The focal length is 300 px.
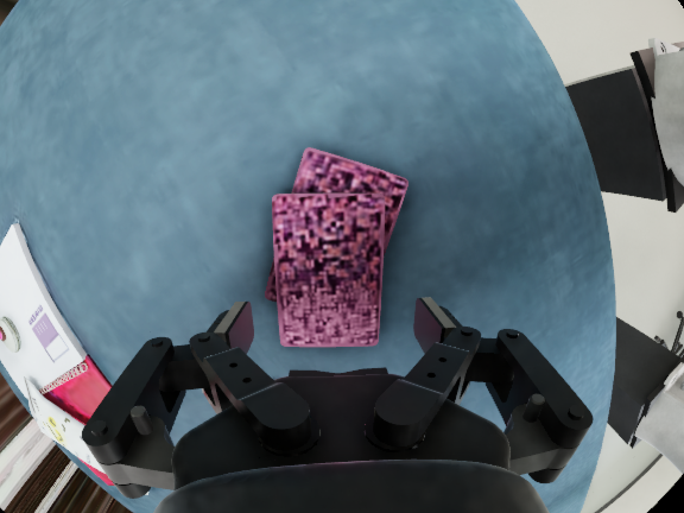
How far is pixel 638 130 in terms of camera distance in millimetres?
173

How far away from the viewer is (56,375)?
18.1 cm

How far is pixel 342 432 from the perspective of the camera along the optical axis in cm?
6.2

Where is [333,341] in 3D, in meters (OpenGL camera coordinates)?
(-0.005, -0.051, -0.172)

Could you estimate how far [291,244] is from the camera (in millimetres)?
156

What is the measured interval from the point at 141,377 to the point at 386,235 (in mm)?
135

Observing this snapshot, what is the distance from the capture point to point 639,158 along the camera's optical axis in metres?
0.189

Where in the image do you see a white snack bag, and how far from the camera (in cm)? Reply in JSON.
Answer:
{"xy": [58, 426], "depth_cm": 18.0}

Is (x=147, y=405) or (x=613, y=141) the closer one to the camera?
(x=147, y=405)

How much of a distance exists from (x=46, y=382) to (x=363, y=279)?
0.355 meters

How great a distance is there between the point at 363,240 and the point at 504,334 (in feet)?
0.280

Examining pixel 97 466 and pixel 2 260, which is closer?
pixel 2 260

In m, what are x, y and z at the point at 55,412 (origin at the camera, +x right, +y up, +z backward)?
(-0.312, -0.172, -0.180)

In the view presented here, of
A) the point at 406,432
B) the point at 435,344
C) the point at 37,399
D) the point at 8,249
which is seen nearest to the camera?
the point at 406,432

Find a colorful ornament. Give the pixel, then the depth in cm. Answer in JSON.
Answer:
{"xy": [10, 335], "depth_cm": 15.7}

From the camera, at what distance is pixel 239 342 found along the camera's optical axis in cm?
12.2

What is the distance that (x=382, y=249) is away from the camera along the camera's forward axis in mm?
159

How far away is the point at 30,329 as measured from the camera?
0.167 meters

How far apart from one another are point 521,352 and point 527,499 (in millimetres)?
75
